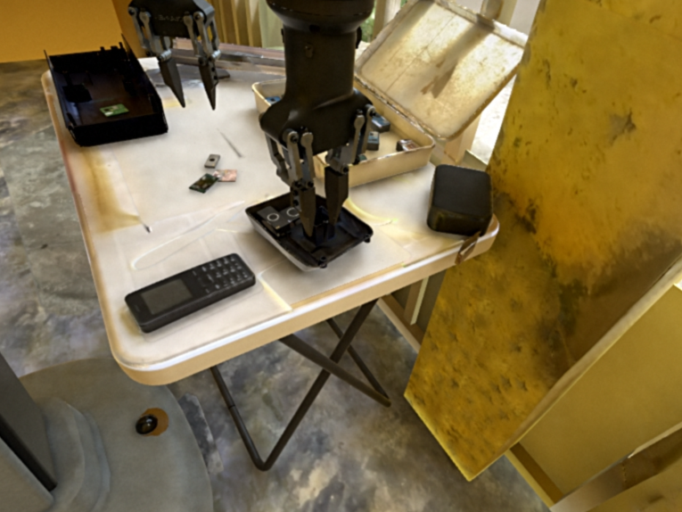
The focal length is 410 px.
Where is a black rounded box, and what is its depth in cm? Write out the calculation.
Location: (467, 195)
Edges: (428, 211), (491, 219)
Apparent size = sqrt((491 - 428)**2 + (219 - 211)**2) = 64 px
True size ~ 8.0 cm
Distance = focal length * true size / apparent size = 410 * 8.0 / 64 = 51.2 cm
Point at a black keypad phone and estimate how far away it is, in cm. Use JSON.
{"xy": [184, 299], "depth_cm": 41.0}
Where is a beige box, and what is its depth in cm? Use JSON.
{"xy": [418, 70], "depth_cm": 71.7}
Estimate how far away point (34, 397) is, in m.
0.834
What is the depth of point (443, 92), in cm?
67.8
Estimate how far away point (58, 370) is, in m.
0.886
